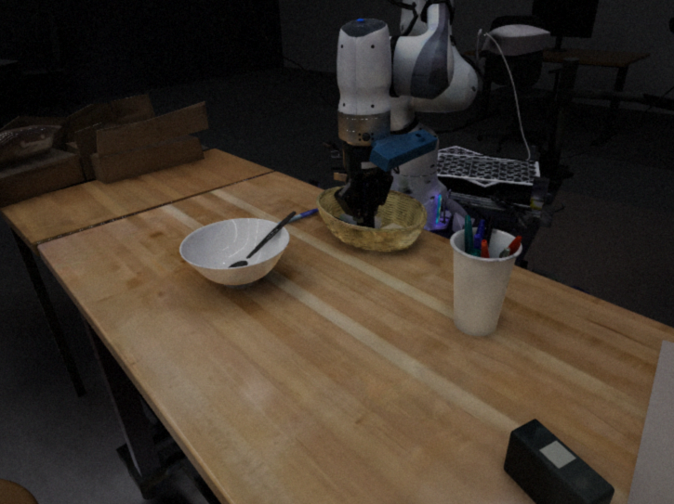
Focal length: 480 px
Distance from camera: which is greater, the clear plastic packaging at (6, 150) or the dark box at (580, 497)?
clear plastic packaging

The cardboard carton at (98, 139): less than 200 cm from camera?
Yes.

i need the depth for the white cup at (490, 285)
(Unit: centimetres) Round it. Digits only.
62

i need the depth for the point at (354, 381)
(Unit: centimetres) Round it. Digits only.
60

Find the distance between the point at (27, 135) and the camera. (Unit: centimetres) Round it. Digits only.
117

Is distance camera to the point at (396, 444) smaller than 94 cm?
Yes.

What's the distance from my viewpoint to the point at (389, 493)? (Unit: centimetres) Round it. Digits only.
47

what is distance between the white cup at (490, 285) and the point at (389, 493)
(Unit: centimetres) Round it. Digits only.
28

